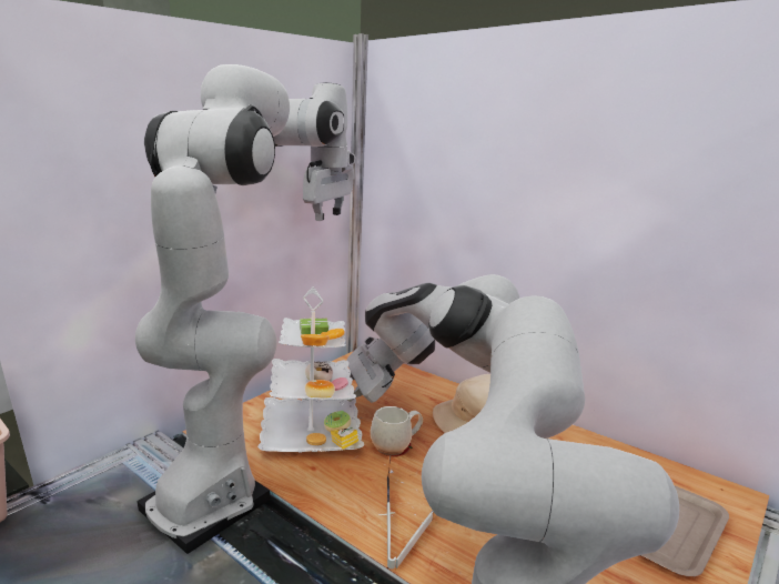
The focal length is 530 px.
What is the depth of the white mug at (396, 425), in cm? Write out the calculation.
Real size ~ 11.4 cm
Edge pixels: (390, 455), (400, 408)
Size in the image = sqrt((400 - 390)**2 + (455 - 408)**2) = 48 px
Distance = focal length * real size / size in the image = 530 * 11.4 / 48 = 125.9 cm
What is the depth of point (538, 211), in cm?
124.6
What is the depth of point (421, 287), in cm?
106.1
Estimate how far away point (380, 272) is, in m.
1.631
